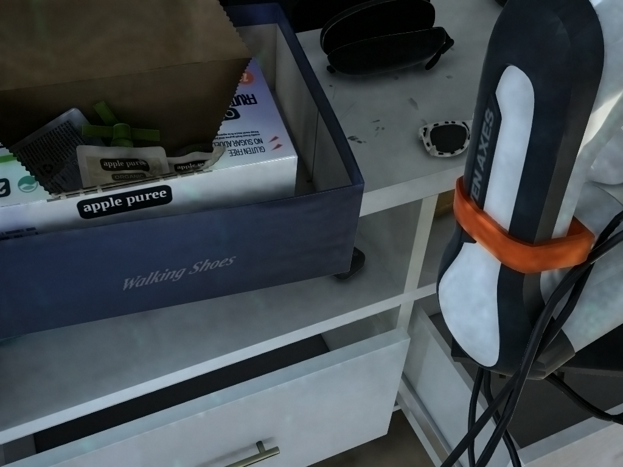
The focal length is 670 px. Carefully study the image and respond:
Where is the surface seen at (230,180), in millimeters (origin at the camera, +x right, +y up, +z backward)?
(-61, 40, -502)

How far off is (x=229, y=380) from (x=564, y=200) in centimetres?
81.9

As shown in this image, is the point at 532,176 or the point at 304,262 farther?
the point at 304,262

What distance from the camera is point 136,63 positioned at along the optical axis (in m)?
0.558

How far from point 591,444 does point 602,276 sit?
478mm

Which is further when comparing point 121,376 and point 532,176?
point 121,376

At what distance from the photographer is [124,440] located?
2.408ft

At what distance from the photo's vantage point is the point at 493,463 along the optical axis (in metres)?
0.806

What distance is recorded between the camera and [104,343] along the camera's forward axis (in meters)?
0.772

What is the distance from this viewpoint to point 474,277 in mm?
385

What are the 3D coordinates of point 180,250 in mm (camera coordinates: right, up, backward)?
(-102, -13, -519)

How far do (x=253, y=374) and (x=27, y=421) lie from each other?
0.422 metres

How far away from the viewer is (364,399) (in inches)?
35.84

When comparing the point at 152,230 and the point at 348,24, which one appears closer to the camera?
the point at 152,230

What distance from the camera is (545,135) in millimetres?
292

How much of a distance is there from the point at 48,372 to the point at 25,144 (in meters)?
0.290

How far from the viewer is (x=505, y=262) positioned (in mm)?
348
